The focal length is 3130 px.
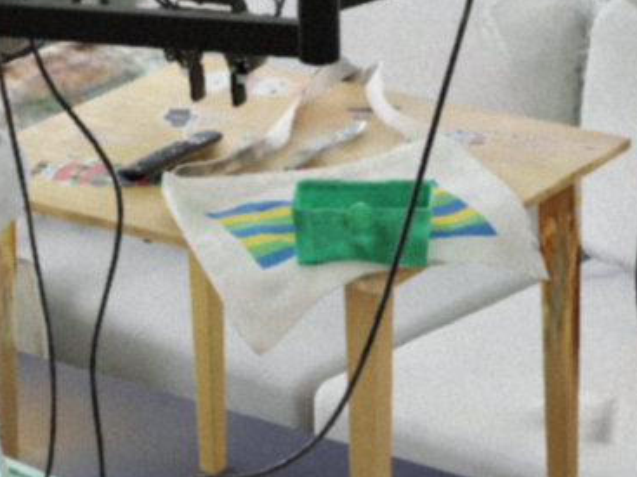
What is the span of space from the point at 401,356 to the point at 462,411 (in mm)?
199

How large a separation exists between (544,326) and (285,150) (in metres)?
0.356

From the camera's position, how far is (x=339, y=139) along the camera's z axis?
344.7 centimetres

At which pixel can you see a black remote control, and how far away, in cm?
[144, 170], 334.3 cm

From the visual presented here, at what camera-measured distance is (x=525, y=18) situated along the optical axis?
4522 millimetres

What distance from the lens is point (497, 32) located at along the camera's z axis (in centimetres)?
455.0

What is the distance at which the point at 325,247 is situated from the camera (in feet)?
10.161

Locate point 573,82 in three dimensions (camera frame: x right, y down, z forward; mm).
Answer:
(367, -224, 4490)

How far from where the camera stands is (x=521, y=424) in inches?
157.41

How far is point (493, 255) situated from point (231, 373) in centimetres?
114.5

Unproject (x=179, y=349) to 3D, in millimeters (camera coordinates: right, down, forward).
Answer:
(-192, 153, 4317)

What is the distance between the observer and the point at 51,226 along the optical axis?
469.3cm

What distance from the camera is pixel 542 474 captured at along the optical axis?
3902 millimetres

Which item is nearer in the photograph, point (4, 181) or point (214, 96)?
point (4, 181)

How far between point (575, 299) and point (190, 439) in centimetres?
68.2

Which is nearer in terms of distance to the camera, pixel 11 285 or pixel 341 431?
pixel 11 285

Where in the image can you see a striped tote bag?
(242, 267)

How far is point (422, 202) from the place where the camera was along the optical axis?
3147 mm

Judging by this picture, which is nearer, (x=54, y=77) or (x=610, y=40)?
(x=610, y=40)
